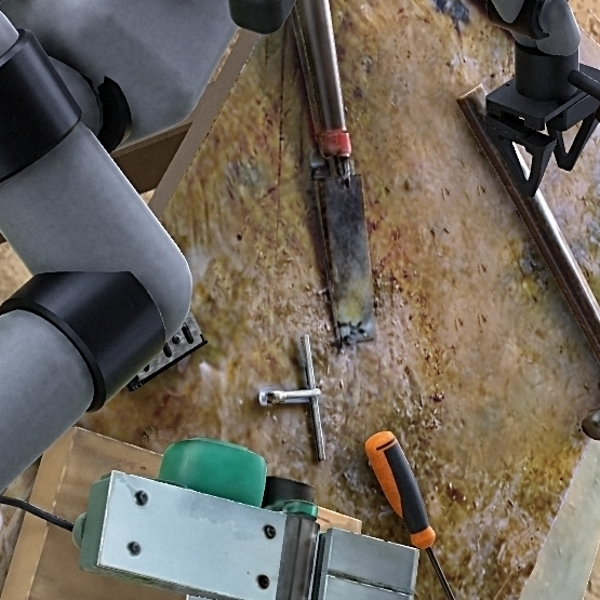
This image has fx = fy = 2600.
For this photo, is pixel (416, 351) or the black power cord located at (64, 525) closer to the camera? the black power cord located at (64, 525)
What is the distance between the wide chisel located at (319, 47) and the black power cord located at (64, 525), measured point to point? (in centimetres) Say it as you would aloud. fifty-three centimetres
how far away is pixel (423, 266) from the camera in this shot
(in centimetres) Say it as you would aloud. two hundred thirty-five centimetres
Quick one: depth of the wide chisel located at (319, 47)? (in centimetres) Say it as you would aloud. two hundred twenty-nine centimetres
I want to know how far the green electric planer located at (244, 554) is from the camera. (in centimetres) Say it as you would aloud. one hundred ninety-nine centimetres
